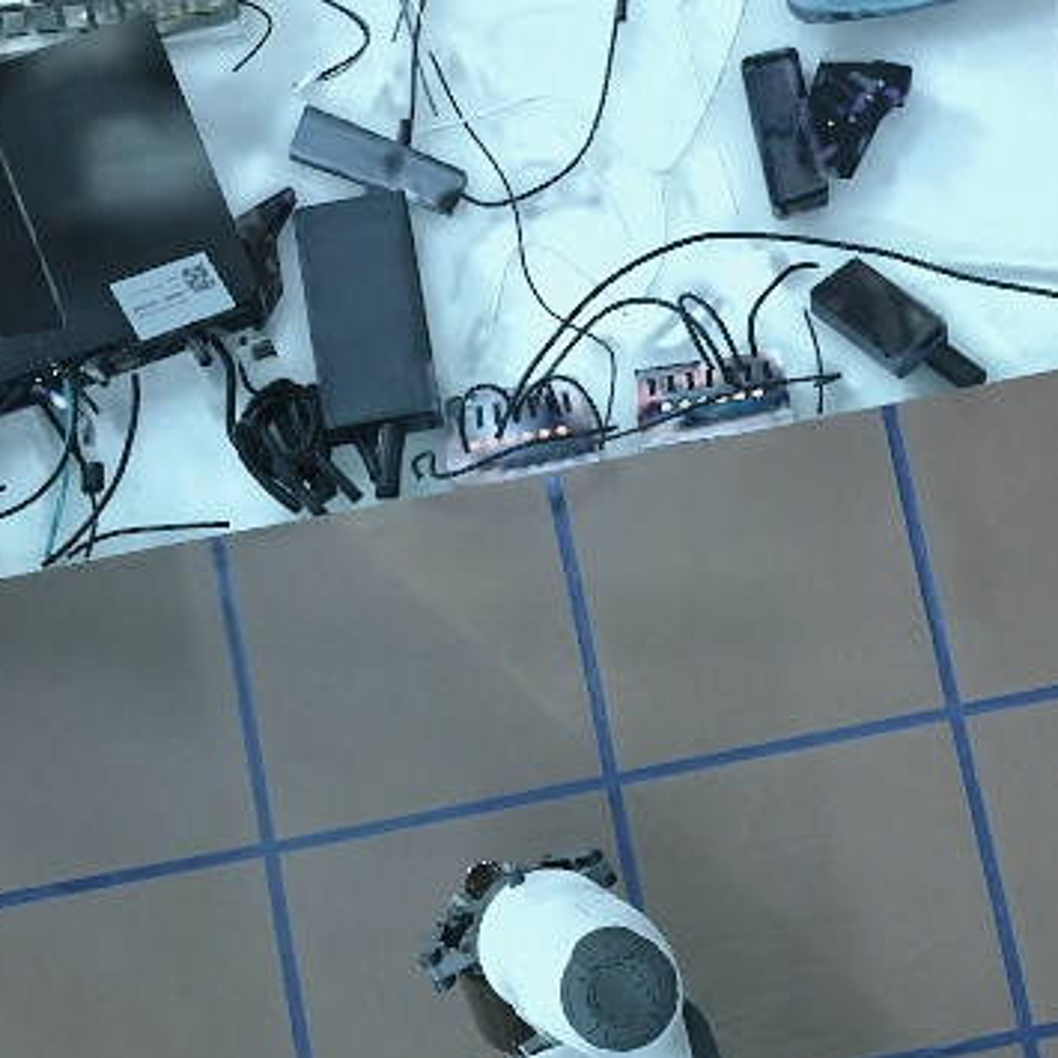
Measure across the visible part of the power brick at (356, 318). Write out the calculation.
Physical size ≈ 8.5 cm
Edges: (310, 327), (425, 307)
Size in the image = sqrt((425 - 310)^2 + (327 - 307)^2) = 117 px
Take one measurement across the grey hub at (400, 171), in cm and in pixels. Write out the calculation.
Physical size ≈ 13.7 cm
Edges: (295, 130), (461, 196)
Size in the image = sqrt((461 - 295)^2 + (196 - 130)^2) = 179 px
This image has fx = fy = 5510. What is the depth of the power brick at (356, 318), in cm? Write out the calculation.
Distance from the camera = focal length * physical size / size in the image = 5510 * 8.5 / 117 = 400.3 cm
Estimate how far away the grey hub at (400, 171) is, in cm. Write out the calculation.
Distance from the camera = focal length * physical size / size in the image = 5510 * 13.7 / 179 = 421.7 cm
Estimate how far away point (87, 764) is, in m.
3.828
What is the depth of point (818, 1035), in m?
3.730
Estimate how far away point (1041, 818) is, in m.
3.781
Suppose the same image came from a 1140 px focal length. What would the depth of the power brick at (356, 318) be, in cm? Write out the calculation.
Distance from the camera = focal length * physical size / size in the image = 1140 * 8.5 / 117 = 82.8 cm
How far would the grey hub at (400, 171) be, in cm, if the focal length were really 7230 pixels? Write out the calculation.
Distance from the camera = focal length * physical size / size in the image = 7230 * 13.7 / 179 = 553.4 cm
